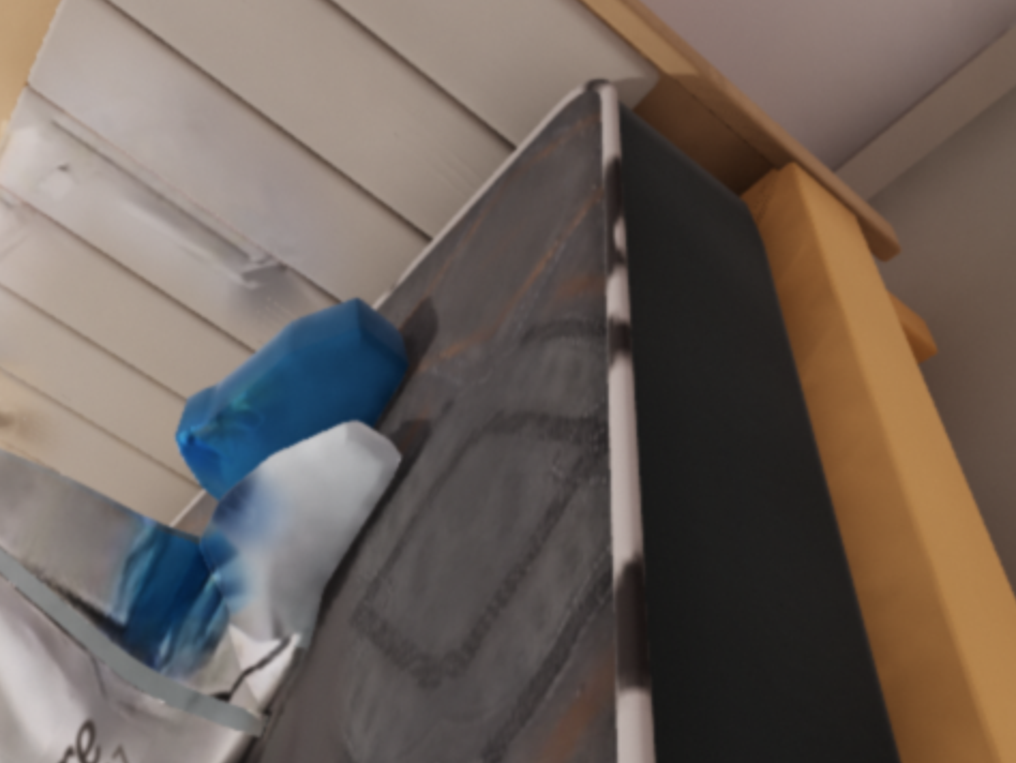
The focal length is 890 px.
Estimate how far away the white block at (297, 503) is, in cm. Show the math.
True size ≈ 19.1 cm
Opposite edges: (231, 642), (335, 426)
Size in pixels = √((335 - 231)² + (642 - 426)²) = 240 px
Distance = focal length · true size / size in pixels = 890 · 19.1 / 240 = 70.8 cm
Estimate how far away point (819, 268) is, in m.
0.81
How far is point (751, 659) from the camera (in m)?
0.46
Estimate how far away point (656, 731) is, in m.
0.39
